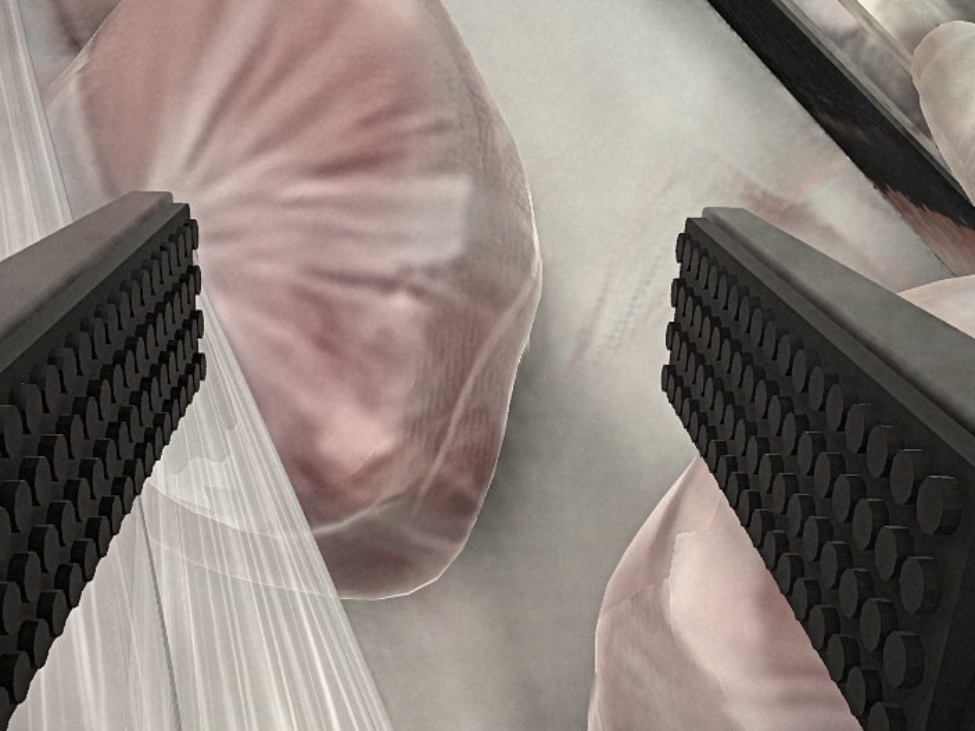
How much left-right adjustment before the fingers are lined up with point (x=756, y=24)?
a) left by 3.5 in
b) right by 3.5 in
b
I want to touch point (x=343, y=427). How should I move, in my own frame?
a) left by 0.6 in, up by 1.2 in and forward by 1.6 in
b) left by 0.6 in, down by 1.2 in and forward by 1.6 in
b
What side-to-side motion aligns the claw with point (x=703, y=720)?
a) right by 1.5 in
b) left by 1.5 in
a
